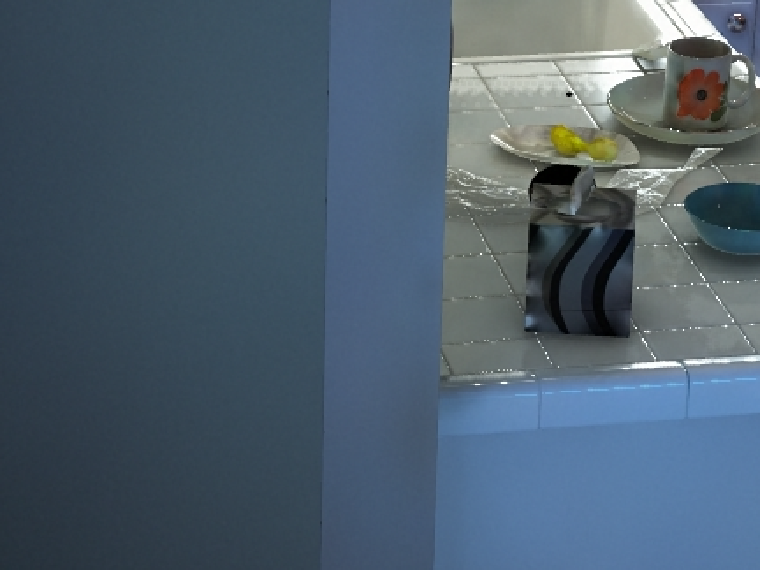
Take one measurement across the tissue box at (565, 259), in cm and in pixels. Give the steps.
Physical span ≈ 11.3 cm
Edges: (527, 257), (633, 263)
Span in pixels = √((633 - 527)² + (263 - 257)²) = 106 px
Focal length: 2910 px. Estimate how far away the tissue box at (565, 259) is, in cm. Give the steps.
Depth = focal length · physical span / span in pixels = 2910 · 11.3 / 106 = 310.2 cm
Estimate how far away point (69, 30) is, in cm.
271.0
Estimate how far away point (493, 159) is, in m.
3.594
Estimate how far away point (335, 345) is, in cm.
289.9
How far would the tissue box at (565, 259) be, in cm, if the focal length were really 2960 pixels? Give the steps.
Depth = focal length · physical span / span in pixels = 2960 · 11.3 / 106 = 315.5 cm
